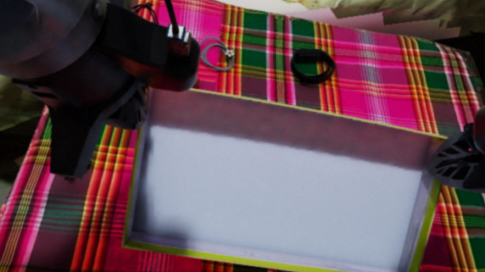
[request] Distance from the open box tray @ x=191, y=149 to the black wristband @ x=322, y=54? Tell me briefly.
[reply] Looks like 30cm.
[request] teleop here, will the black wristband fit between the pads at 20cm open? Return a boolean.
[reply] true
